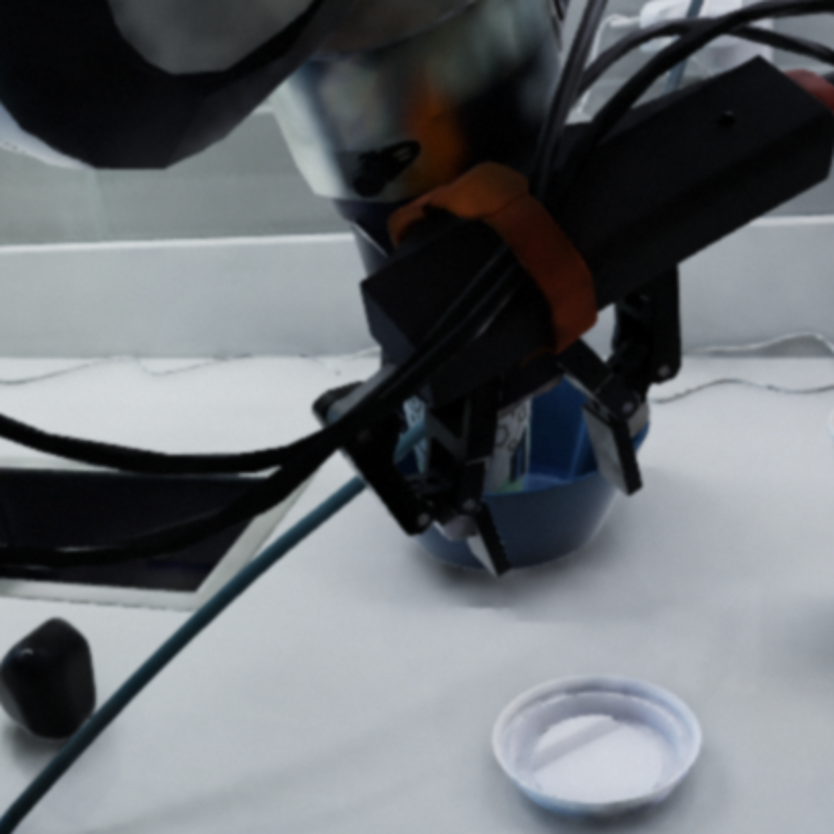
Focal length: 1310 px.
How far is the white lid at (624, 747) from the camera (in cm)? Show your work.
True span ≈ 9.2 cm
Opposite edges: (493, 747), (698, 747)
Span in the image = 698 - 493 = 205 px
Depth = focal length · true span / span in the image = 1310 · 9.2 / 205 = 58.8 cm
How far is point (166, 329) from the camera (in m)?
1.15
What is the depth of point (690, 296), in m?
0.98
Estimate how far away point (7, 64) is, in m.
0.28
